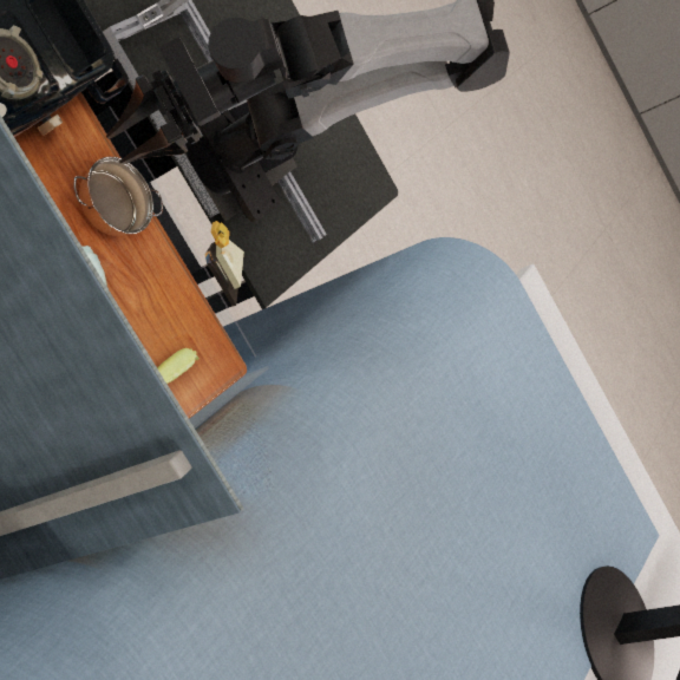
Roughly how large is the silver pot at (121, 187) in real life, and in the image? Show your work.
True size ≈ 9.7 cm
Edges: (91, 168), (143, 229)
Size in pixels = √((143 - 91)² + (229 - 168)²) = 80 px
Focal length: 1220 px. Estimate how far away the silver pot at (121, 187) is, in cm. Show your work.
Depth = focal length × true size / size in pixels = 1220 × 9.7 / 80 = 147.9 cm
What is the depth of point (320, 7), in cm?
319.3
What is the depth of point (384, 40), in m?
1.384
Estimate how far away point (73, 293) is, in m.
1.072
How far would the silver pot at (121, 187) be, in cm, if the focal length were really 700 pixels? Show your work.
Depth = focal length × true size / size in pixels = 700 × 9.7 / 80 = 84.9 cm
